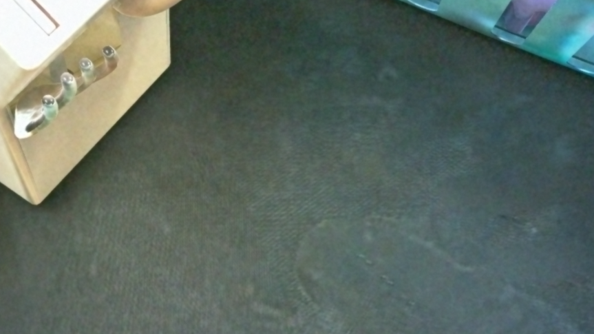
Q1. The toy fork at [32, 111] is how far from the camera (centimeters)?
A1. From the look of it, the toy fork at [32, 111] is 18 cm from the camera.

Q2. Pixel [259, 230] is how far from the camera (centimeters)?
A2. From the look of it, pixel [259, 230] is 25 cm from the camera.

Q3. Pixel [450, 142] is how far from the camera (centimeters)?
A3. From the look of it, pixel [450, 142] is 27 cm from the camera.

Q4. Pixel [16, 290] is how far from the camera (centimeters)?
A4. From the look of it, pixel [16, 290] is 23 cm from the camera.

